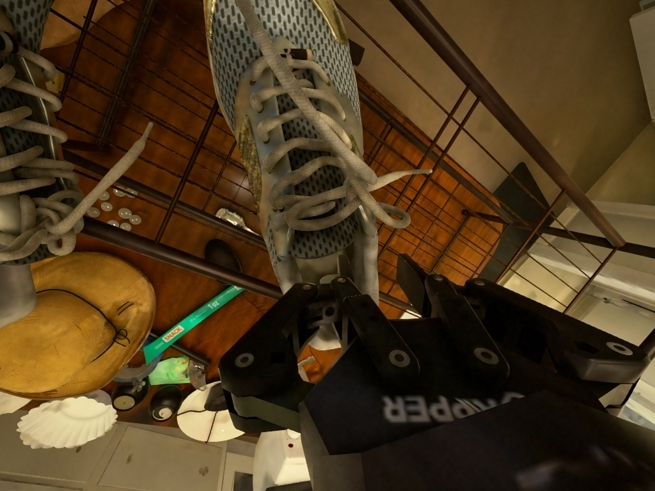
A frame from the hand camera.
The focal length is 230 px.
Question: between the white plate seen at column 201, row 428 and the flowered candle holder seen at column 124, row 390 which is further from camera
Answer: The white plate, by depth.

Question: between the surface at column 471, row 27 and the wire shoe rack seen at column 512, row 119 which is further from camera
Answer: The surface at column 471, row 27, by depth.

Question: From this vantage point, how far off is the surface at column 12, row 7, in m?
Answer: Looks like 0.112 metres.

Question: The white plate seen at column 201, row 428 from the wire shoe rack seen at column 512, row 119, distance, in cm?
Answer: Roughly 93.8 centimetres.

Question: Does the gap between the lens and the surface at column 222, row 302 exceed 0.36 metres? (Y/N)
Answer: Y

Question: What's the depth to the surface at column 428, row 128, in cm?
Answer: 137.8 centimetres or so.

